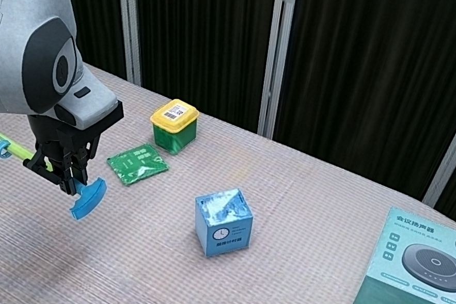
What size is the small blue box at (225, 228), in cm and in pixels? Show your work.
Real span ≈ 10.5 cm
Edges: (216, 193), (231, 250)
Span in the image = √((231 - 216)² + (250 - 193)²) = 59 px
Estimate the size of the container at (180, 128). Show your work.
Real span ≈ 11.0 cm
Edges: (154, 141), (195, 108)
Span in the image = √((195 - 154)² + (141 - 108)²) = 53 px
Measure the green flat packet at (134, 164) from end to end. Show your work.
Real span ≈ 9.5 cm
Edges: (115, 172), (159, 155)
Span in the image = √((159 - 115)² + (172 - 155)²) = 47 px
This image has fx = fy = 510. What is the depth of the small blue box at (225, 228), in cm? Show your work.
Distance = focal length × real span / span in the image = 510 × 10.5 / 59 = 90.8 cm
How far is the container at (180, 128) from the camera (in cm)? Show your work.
Distance = focal length × real span / span in the image = 510 × 11.0 / 53 = 105.8 cm
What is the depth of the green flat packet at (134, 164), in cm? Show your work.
Distance = focal length × real span / span in the image = 510 × 9.5 / 47 = 103.1 cm
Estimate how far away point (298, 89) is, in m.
1.44
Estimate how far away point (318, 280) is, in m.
0.87
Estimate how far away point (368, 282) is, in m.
0.77
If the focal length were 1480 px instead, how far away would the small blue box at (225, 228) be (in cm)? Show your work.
Distance = focal length × real span / span in the image = 1480 × 10.5 / 59 = 263.4 cm
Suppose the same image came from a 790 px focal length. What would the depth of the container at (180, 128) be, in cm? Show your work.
Distance = focal length × real span / span in the image = 790 × 11.0 / 53 = 164.0 cm
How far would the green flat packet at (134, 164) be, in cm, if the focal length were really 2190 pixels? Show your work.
Distance = focal length × real span / span in the image = 2190 × 9.5 / 47 = 442.7 cm
